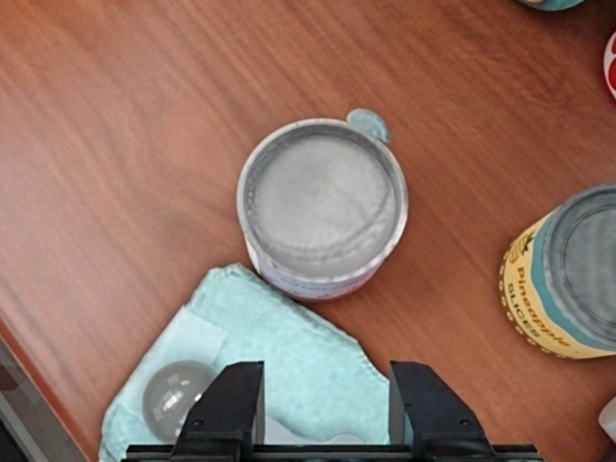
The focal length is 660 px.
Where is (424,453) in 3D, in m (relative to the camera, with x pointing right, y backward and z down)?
(0.027, -0.154, 0.052)

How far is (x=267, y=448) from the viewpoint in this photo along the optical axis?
158mm

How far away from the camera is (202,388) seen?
25.8 cm

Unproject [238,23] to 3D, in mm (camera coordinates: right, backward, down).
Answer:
(-35, -330, -104)

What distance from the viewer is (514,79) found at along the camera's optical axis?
1.075ft

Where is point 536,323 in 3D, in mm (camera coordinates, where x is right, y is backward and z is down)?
(94, -271, 38)

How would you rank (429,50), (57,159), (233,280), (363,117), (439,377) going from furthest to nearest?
1. (429,50)
2. (57,159)
3. (233,280)
4. (363,117)
5. (439,377)

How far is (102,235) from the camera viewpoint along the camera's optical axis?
0.987ft

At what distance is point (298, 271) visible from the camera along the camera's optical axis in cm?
25.2

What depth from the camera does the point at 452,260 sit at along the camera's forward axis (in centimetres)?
30.4

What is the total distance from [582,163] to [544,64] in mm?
54

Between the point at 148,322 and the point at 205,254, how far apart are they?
39 mm

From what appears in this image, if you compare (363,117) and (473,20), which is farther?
(473,20)

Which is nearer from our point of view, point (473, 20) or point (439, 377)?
point (439, 377)

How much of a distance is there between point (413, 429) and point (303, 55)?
220 mm

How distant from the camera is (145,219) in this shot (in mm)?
304

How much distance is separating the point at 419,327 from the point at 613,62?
0.159 m

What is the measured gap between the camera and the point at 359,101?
32.2cm

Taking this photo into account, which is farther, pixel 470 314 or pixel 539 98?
pixel 539 98

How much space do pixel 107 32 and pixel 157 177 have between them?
0.080m

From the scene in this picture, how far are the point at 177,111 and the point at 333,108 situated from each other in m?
0.076

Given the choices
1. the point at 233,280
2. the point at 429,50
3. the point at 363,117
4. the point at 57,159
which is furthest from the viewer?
the point at 429,50

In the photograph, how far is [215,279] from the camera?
0.288m
